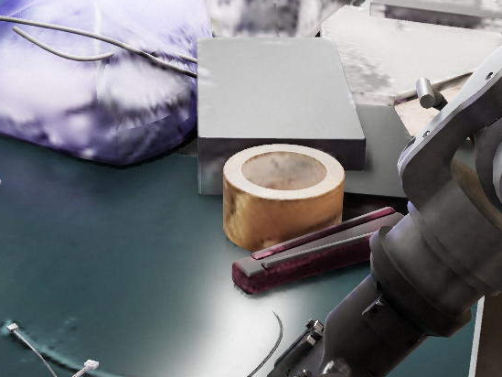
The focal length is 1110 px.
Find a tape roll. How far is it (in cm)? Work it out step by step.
Pixel: (307, 190)
Edge pixels: (223, 198), (342, 198)
Span in pixels = 342 - 223 = 119 px
Actual span ~ 10.9 cm
Distance from the camera = focal length * actual span / span in pixels = 1110 * 10.9 / 119 = 101.7 cm
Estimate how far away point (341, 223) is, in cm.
100.2
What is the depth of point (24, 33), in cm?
110.7
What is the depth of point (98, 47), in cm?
112.8
